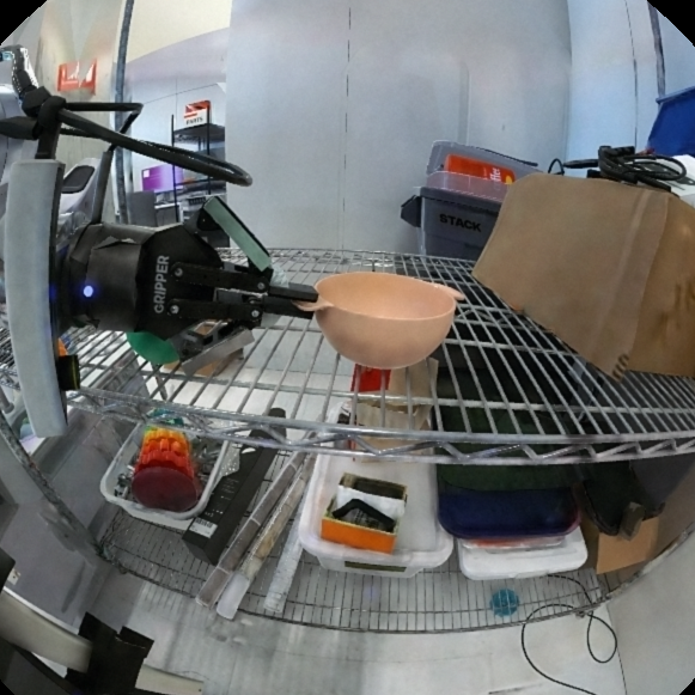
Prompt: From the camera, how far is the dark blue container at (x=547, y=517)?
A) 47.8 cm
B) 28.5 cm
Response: A)

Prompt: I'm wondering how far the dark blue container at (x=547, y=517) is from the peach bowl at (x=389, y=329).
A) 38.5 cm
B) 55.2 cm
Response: B)

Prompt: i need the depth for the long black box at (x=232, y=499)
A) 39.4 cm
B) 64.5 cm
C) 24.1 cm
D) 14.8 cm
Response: B)

